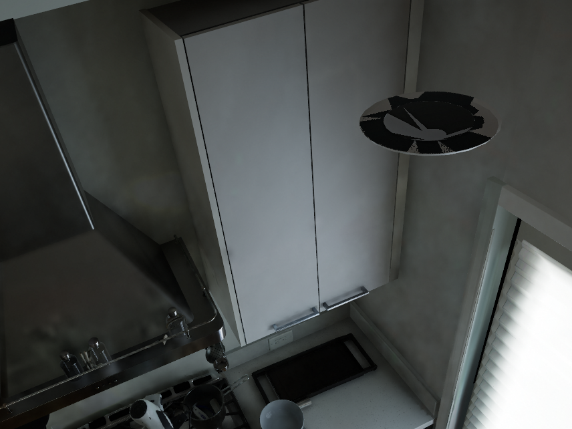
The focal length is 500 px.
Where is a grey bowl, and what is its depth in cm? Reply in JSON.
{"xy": [280, 425], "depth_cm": 203.1}
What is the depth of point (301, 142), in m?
1.378
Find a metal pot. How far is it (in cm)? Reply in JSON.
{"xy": [200, 392], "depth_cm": 213.5}
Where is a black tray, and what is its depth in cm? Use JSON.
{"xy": [292, 382], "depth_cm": 220.7}
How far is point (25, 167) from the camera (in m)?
1.222
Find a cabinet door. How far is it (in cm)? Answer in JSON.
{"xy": [262, 148], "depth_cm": 134.1}
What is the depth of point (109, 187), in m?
1.597
